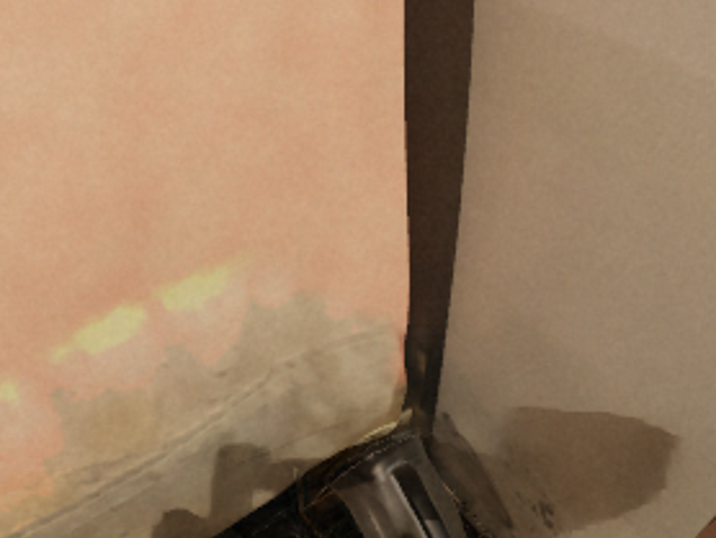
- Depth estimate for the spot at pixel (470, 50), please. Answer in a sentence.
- The z-distance from the camera to the spot at pixel (470, 50) is 58.7 centimetres.
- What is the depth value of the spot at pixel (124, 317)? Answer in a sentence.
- The spot at pixel (124, 317) is at a depth of 60.9 centimetres.
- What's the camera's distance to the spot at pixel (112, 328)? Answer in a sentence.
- The distance between the lens and the spot at pixel (112, 328) is 60.5 centimetres.
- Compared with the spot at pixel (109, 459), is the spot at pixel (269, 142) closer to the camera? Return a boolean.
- True
